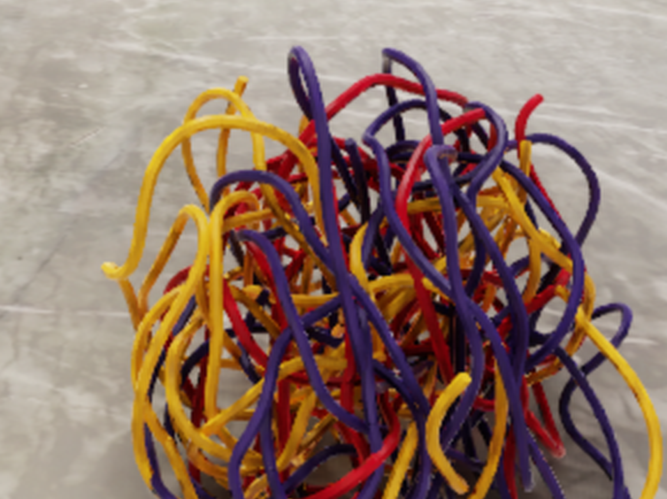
how far away is the yellow cable seen at (x=175, y=295) from the camera in this shot
No need to be exact. Reply in plain English.
Answer: The distance from the camera to the yellow cable seen at (x=175, y=295) is 0.18 metres.
does the spot at pixel (x=578, y=419) exceed 0.11 metres in distance from the camera
Write 1 for yes and 0 for no.
Answer: 1
What's the depth of the spot at pixel (x=51, y=58) in this frame? No need to be exact. Reply in plain English.
Answer: The camera is separated from the spot at pixel (x=51, y=58) by 0.42 metres.
Check whether the distance from the camera to the spot at pixel (x=274, y=162) exceeds 0.4 metres. Write 1 for yes and 0 for no.
Answer: 0
The spot at pixel (x=116, y=58) vs the spot at pixel (x=431, y=277): is the first one nearer the camera? Write 1 for yes and 0 for no.
Answer: 0
Distance, the spot at pixel (x=431, y=277) to the yellow cable seen at (x=175, y=295)? No need to be exact. Reply in plain English.
Answer: The straight-line distance between the spot at pixel (x=431, y=277) and the yellow cable seen at (x=175, y=295) is 0.04 metres.
